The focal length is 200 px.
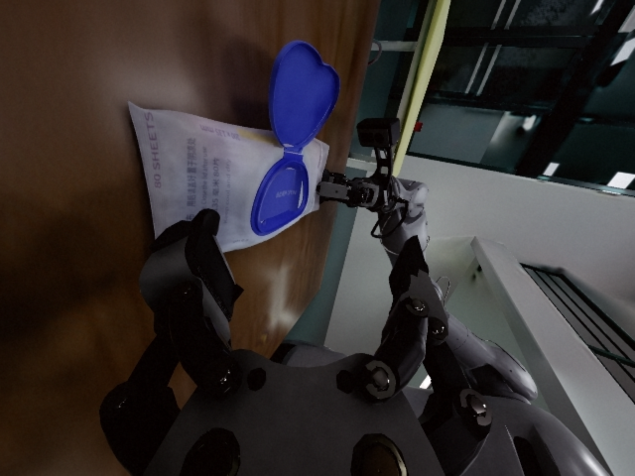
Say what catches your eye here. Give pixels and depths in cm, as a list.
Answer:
- white wet wipes pack (260, 193): 17.0 cm

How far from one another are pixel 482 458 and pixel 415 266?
1.589 feet

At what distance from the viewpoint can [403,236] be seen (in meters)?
0.457

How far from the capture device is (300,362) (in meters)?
0.485

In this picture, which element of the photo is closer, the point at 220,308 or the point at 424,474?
the point at 424,474

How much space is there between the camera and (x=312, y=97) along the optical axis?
183 millimetres

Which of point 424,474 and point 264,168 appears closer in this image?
point 424,474

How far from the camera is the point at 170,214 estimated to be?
13.2 centimetres

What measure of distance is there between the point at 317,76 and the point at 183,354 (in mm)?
206

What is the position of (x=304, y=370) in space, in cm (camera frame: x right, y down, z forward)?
(-0.4, 4.0, 6.1)

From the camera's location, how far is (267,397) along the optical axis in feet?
0.185

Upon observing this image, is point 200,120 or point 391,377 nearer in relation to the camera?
point 391,377

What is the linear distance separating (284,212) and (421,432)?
197 millimetres

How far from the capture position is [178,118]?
0.377 ft

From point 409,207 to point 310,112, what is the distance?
0.266 m

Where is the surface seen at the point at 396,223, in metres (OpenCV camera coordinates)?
(0.174, -0.032, 0.450)

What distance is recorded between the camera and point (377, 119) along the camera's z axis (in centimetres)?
32.4

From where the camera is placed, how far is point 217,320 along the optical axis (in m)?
0.089
